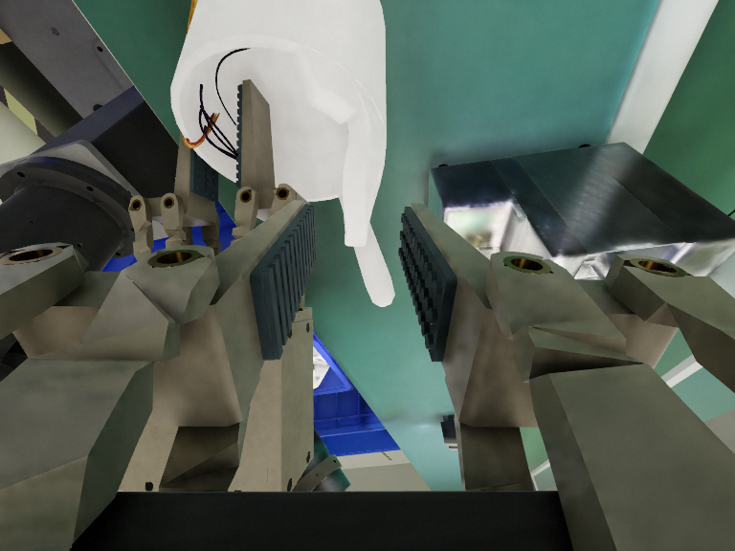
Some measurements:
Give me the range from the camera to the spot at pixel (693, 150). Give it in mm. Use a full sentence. The distance from the camera to the spot at pixel (693, 150) is 323 mm.
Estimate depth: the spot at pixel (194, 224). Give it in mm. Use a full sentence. The depth at the spot at pixel (194, 224) is 166 mm.
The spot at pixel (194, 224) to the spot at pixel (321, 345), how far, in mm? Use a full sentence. The distance of the spot at pixel (194, 224) from the spot at pixel (321, 345) is about 578 mm.
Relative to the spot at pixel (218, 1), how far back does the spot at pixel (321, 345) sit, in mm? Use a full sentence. The depth offset of the spot at pixel (321, 345) relative to the spot at pixel (218, 1) is 599 mm.
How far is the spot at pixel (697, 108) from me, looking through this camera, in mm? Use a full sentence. Judging by eye, the spot at pixel (697, 108) is 290 mm from the camera.
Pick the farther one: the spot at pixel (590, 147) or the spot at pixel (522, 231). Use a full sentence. In this photo, of the spot at pixel (590, 147) and the spot at pixel (522, 231), the more distant one is the spot at pixel (590, 147).
